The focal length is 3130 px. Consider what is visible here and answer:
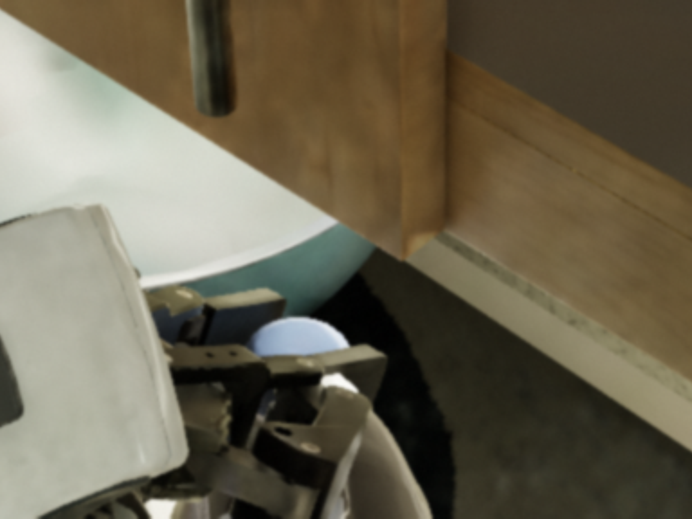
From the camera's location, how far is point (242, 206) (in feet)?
4.40

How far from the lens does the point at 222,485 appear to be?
0.80 m

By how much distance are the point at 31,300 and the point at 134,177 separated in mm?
666

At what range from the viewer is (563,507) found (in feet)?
4.01

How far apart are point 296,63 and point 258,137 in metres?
0.04

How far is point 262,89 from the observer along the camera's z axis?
88.2 cm

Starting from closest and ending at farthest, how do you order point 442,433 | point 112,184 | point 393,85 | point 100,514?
point 100,514 → point 393,85 → point 442,433 → point 112,184

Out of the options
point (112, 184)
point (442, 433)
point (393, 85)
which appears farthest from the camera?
point (112, 184)

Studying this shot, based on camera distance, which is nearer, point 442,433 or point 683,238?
point 683,238

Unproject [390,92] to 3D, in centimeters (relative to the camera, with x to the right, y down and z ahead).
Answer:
(1.2, -4.5, 83.8)

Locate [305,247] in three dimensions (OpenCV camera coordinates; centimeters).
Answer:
(-1.5, -0.4, 115.7)

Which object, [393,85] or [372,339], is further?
[372,339]

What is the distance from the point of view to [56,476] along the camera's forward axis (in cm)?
69.6

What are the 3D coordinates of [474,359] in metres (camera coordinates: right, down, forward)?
(0.053, 0.041, 1.282)

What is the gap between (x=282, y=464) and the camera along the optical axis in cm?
79.7

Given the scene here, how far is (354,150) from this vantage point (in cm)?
86.5

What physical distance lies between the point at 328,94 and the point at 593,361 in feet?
1.56

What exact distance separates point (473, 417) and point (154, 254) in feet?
0.54

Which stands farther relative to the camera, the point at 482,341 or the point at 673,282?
the point at 482,341

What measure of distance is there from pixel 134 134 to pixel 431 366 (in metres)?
0.18

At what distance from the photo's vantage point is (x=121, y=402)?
0.69 m

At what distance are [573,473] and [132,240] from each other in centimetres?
22.6

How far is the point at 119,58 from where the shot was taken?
928 millimetres
